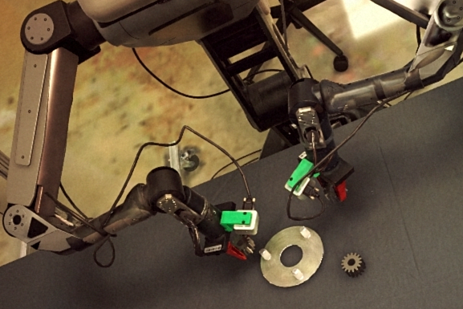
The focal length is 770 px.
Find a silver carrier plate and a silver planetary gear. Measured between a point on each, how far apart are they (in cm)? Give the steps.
Silver carrier plate: pixel (297, 237), depth ≈ 157.6 cm
Silver planetary gear: pixel (351, 268), depth ≈ 147.1 cm
Difference in the image plane ≈ 11.8 cm
Depth difference = 157.6 - 147.1 = 10.5 cm
Straight-line distance = √(difference in the image plane² + depth difference²) = √(11.8² + 10.5²) = 15.8 cm
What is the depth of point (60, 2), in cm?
141.8
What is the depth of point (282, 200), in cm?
165.0
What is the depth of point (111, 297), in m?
1.70
